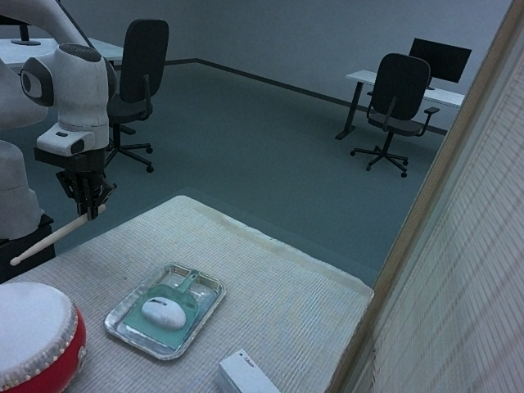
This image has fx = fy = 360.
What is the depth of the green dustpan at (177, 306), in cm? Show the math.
True size ≈ 13.2 cm
Edges: (148, 289), (195, 317)
Size in pixels = √((195 − 148)² + (317 − 289)²) = 55 px
Depth = focal length × true size ÷ size in pixels = 360 × 13.2 ÷ 55 = 86.4 cm
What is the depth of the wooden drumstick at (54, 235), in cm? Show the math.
True size ≈ 17.9 cm
Edges: (10, 263), (87, 216)
Size in pixels = √((87 − 10)² + (263 − 216)²) = 90 px
Depth = focal length × true size ÷ size in pixels = 360 × 17.9 ÷ 90 = 71.6 cm
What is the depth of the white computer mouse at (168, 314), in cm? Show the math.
True size ≈ 10.4 cm
Edges: (143, 304), (185, 321)
Size in pixels = √((185 − 143)² + (321 − 304)²) = 45 px
Depth = focal length × true size ÷ size in pixels = 360 × 10.4 ÷ 45 = 83.2 cm
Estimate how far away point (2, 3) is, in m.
0.704
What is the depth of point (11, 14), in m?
0.729
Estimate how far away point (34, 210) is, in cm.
100.0
